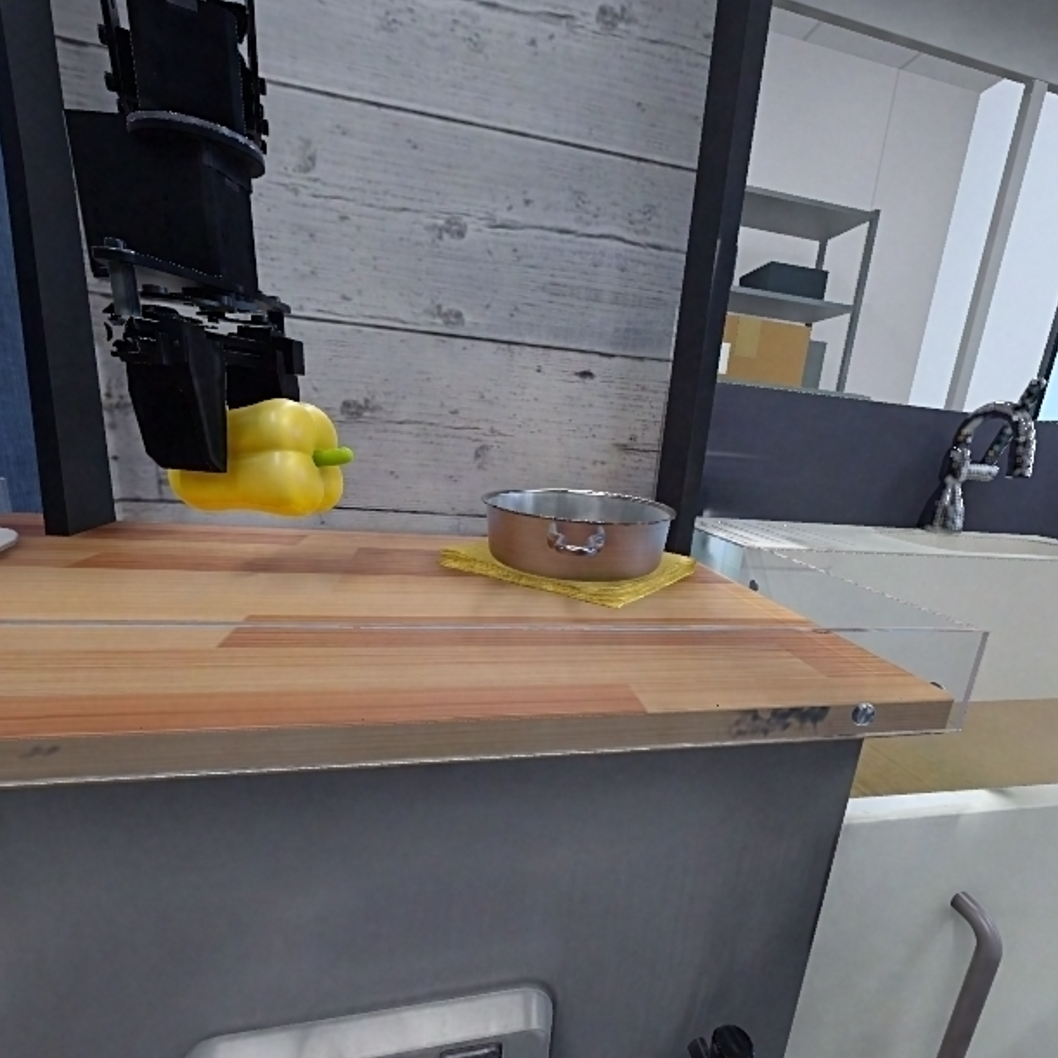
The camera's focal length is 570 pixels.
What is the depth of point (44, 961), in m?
0.15
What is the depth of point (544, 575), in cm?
25.9
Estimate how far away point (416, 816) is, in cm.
16.9
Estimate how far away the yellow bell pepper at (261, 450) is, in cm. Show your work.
Real size: about 4.1 cm
Edges: (257, 510), (265, 400)
Size in pixels = sqrt((265 - 257)^2 + (510 - 400)^2) = 110 px
Distance = focal length * real size / size in pixels = 570 * 4.1 / 110 = 21.2 cm
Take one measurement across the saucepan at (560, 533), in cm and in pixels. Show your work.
Real size: about 8.5 cm
Edges: (488, 529), (666, 541)
Size in pixels = sqrt((666 - 488)^2 + (541 - 529)^2) = 178 px
